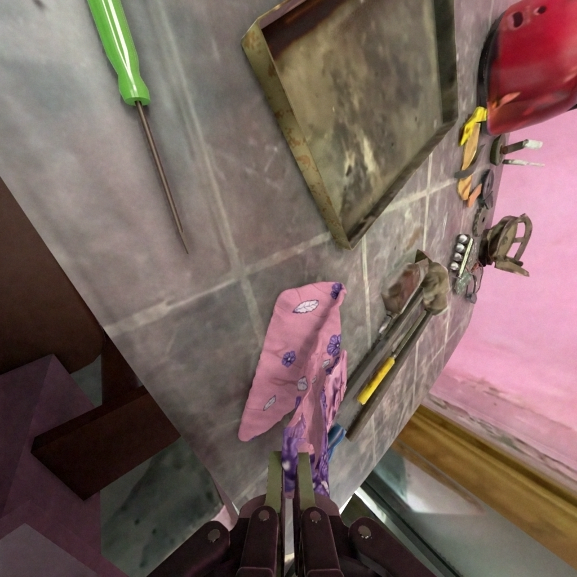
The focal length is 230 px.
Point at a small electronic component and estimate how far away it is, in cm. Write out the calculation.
Position in the image: (460, 262)
Opposite edges: (453, 277), (466, 234)
Size in the image = sqrt((466 - 453)**2 + (277 - 234)**2) = 45 px
True size ~ 7.7 cm
Distance = focal length * true size / size in the image = 230 * 7.7 / 45 = 39.4 cm
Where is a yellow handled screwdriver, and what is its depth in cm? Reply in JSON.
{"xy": [380, 374], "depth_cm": 30.7}
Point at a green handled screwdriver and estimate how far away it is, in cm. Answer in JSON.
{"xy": [126, 61], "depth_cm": 9.3}
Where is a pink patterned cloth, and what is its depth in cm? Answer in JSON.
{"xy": [302, 313], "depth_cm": 19.2}
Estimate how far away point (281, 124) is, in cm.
14.9
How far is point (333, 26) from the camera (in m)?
0.16
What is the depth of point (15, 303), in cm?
32.3
